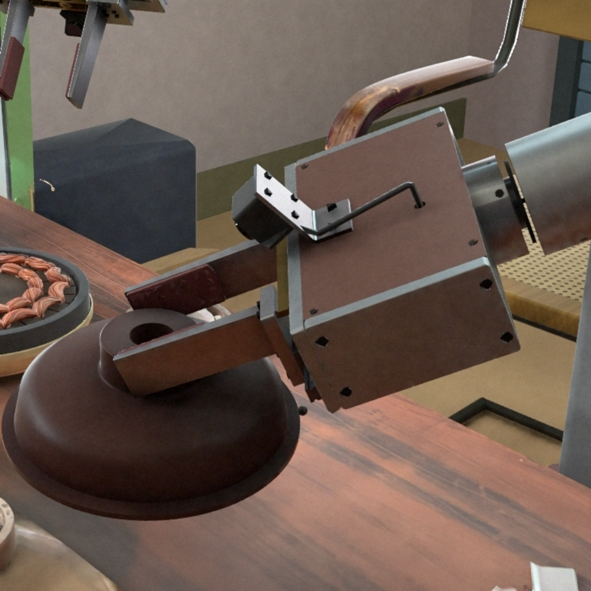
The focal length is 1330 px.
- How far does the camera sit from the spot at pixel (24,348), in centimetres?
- 88.4 cm
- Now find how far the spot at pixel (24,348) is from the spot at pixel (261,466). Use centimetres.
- 32.8 cm
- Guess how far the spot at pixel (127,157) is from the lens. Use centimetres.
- 252.3 cm
